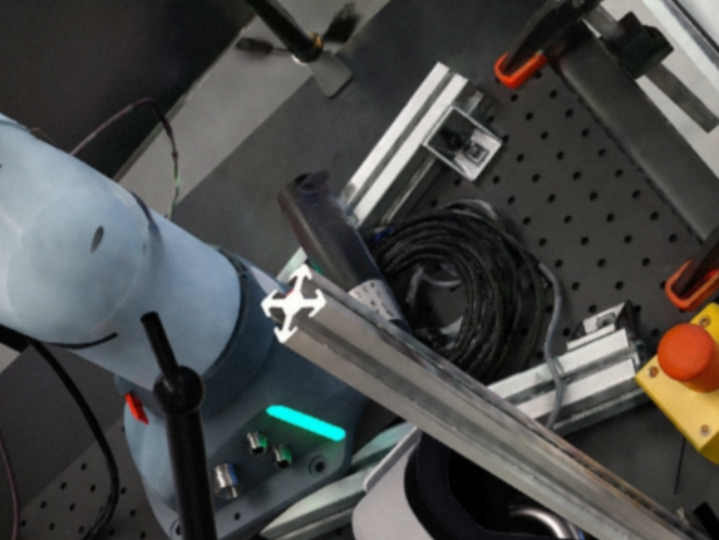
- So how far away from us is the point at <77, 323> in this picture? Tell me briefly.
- 1033mm from the camera.
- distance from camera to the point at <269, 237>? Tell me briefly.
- Maybe 1506mm.
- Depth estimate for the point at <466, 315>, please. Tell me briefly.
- 1293mm or so.
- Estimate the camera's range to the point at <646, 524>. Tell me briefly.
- Maybe 1044mm.
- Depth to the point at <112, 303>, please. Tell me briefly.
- Roughly 1042mm from the viewpoint.
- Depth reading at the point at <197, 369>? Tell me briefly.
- The camera is 1208mm from the point at <197, 369>.
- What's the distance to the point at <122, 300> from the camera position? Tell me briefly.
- It's 1056mm away.
